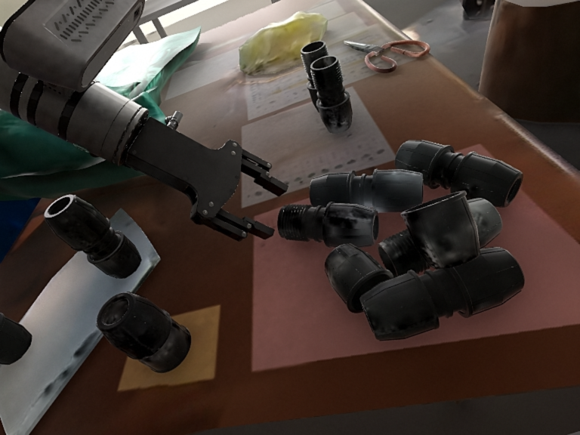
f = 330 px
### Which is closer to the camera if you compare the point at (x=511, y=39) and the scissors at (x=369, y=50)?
scissors at (x=369, y=50)

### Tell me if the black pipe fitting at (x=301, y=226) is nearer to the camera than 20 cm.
no

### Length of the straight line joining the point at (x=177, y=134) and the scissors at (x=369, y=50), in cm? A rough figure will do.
46

